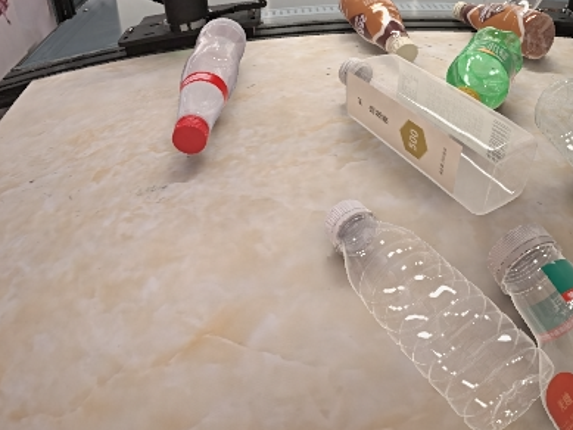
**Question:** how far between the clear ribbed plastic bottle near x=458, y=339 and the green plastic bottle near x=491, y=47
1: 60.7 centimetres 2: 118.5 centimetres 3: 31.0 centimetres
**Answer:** 3

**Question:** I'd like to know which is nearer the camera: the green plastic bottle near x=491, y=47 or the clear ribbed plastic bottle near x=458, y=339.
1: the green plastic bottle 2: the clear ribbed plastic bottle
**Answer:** 2

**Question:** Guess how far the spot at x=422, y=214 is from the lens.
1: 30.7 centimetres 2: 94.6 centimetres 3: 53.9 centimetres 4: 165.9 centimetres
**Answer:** 1

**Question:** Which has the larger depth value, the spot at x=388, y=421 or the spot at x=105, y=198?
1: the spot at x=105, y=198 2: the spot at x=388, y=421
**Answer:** 1

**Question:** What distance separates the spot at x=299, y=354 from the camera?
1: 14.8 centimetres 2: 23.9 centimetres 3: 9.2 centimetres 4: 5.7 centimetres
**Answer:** 2

